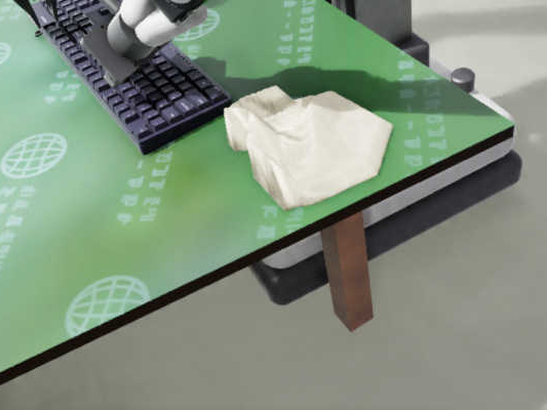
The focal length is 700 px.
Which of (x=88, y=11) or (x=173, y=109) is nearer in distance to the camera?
(x=173, y=109)

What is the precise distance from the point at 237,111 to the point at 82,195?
0.656 ft

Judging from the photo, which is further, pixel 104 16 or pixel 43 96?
pixel 104 16

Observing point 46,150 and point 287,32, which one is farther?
point 287,32

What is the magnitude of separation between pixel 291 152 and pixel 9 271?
32.4cm

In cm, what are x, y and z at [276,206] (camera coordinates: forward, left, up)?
(72.9, -0.3, -0.2)

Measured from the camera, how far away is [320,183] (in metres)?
0.728

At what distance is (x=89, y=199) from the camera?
78.5 cm

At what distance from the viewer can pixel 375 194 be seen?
2.373 feet

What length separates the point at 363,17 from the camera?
1071mm

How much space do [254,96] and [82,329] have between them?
33.1 cm

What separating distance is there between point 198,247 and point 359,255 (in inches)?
13.55

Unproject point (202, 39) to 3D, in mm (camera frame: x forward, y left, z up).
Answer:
(974, 99, 231)

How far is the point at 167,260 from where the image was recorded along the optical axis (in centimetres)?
70.2

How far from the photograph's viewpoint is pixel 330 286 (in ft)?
3.504

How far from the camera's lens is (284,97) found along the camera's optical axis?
821 mm

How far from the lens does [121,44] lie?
0.797 m
